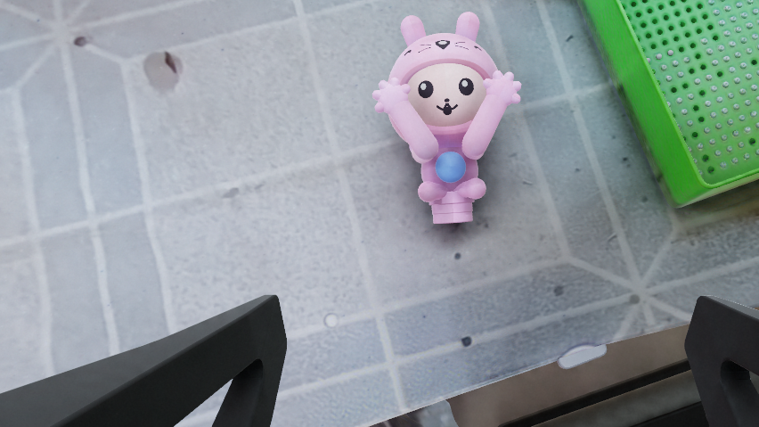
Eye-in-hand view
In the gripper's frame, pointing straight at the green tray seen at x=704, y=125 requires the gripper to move down.
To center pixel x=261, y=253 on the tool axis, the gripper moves 4.3 in left and 2.8 in down.
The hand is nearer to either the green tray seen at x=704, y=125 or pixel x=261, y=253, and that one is pixel x=261, y=253.
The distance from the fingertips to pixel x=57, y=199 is 11.3 in.
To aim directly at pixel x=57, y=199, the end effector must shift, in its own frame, down.
